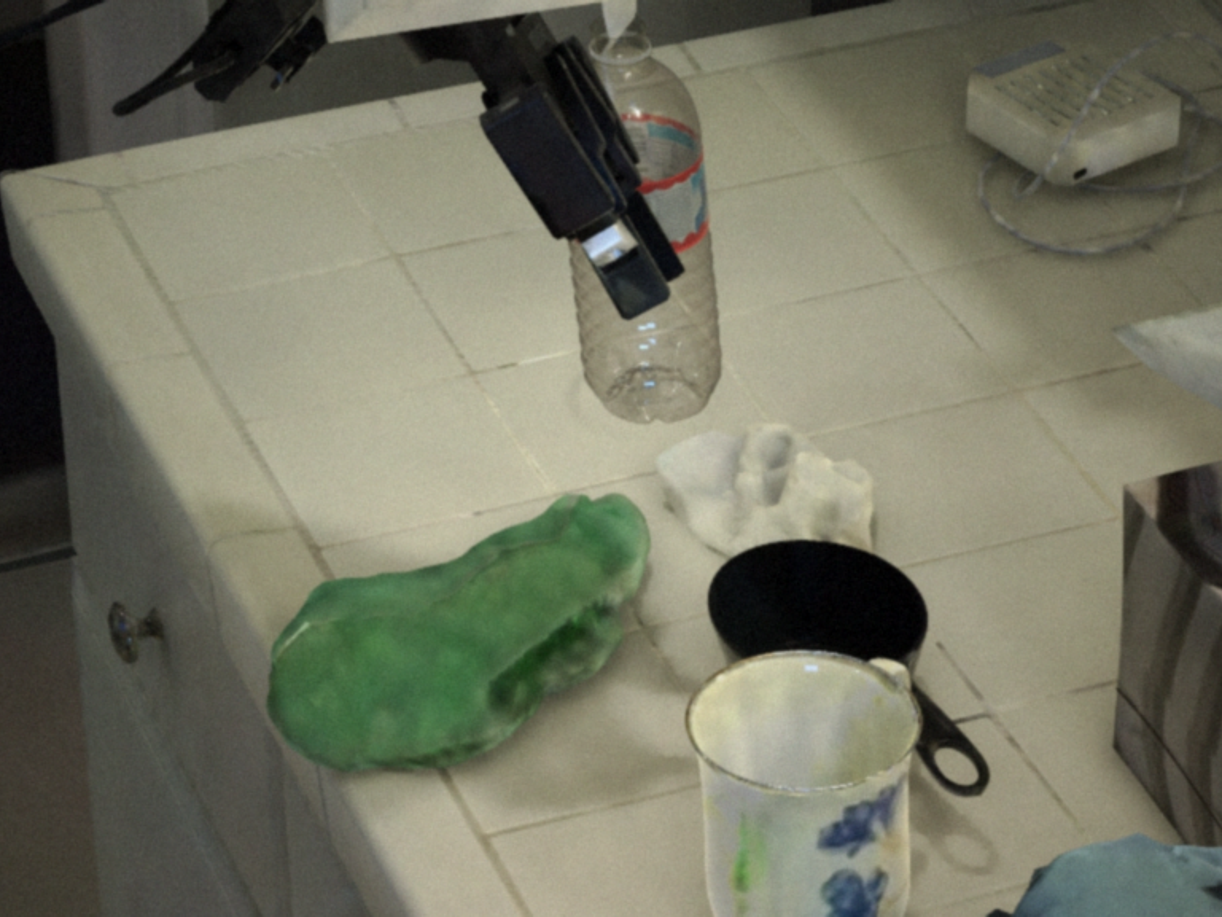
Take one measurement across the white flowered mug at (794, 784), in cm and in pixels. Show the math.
Real span ~ 7.8 cm
Opposite edges: (702, 784), (908, 784)
Span in the image = 908 - 702 = 206 px
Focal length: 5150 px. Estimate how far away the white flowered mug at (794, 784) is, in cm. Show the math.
Distance from the camera = focal length * real span / span in the image = 5150 * 7.8 / 206 = 195.0 cm
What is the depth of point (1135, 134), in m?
2.477
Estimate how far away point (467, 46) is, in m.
1.981
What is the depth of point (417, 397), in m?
2.338
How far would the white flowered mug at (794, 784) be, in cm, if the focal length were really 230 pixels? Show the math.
Distance from the camera = focal length * real span / span in the image = 230 * 7.8 / 206 = 8.7 cm
